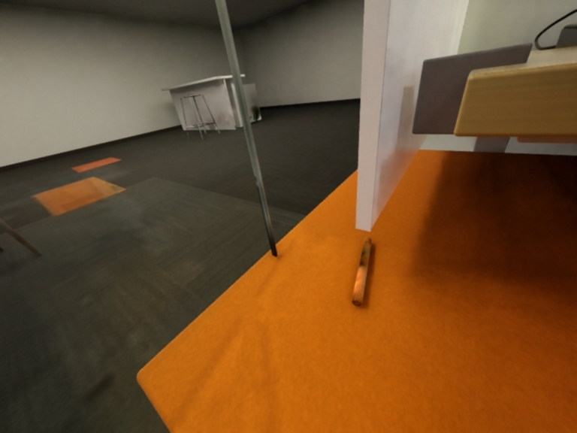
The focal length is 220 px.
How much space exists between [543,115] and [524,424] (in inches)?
5.93

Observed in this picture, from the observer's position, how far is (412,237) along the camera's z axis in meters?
0.24

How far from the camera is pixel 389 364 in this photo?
13.8 centimetres

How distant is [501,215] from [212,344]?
13.04 inches

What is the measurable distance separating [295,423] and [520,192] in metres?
0.37

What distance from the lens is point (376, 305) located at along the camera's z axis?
17.4 cm

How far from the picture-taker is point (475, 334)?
0.481 ft

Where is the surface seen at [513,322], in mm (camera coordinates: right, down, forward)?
(156, 74, 150)

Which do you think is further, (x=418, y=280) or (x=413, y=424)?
(x=418, y=280)

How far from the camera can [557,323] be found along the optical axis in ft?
0.48

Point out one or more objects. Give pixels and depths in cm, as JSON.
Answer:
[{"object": "thin brown rod", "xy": [358, 285], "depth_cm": 18.3}]

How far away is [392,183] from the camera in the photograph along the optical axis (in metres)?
0.22

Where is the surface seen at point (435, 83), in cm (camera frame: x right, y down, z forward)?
(10.6, -9.6, 15.6)

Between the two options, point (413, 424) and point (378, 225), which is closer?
point (413, 424)

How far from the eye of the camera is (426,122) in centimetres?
17.0

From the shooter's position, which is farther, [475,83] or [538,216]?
[538,216]

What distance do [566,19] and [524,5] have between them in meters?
0.10

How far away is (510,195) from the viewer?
11.11 inches
